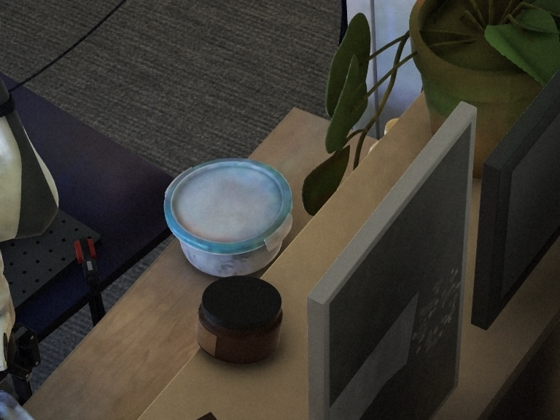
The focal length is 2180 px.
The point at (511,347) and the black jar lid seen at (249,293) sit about 0.2 m from each other.
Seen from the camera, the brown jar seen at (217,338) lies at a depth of 1.8 m.
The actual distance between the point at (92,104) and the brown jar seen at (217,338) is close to 2.5 m.
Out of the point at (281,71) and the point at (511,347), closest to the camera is the point at (511,347).
